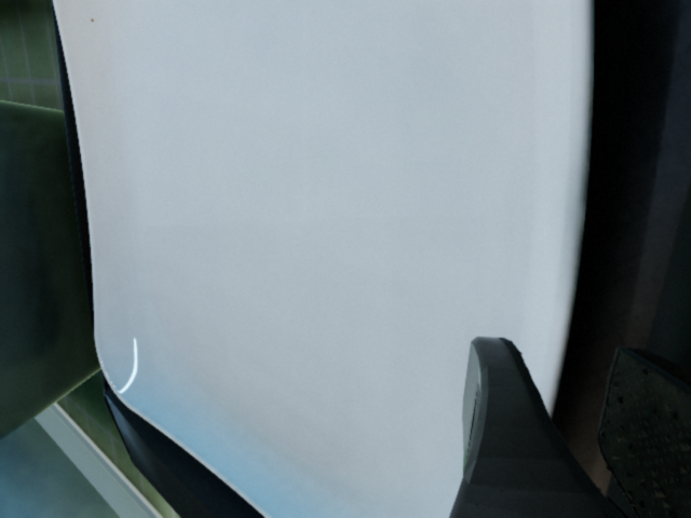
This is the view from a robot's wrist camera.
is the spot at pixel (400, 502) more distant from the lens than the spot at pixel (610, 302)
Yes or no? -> Yes
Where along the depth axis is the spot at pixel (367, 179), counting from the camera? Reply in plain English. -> Roughly 178 mm.
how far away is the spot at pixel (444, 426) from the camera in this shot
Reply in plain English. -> It's 180 mm away.
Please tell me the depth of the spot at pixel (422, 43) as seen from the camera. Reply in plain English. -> 153 mm, roughly.
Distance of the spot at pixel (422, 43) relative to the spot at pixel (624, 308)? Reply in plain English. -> Around 82 mm.
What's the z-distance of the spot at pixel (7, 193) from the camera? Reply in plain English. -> Somewhere near 309 mm.
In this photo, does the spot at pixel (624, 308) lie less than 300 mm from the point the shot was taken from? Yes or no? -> Yes
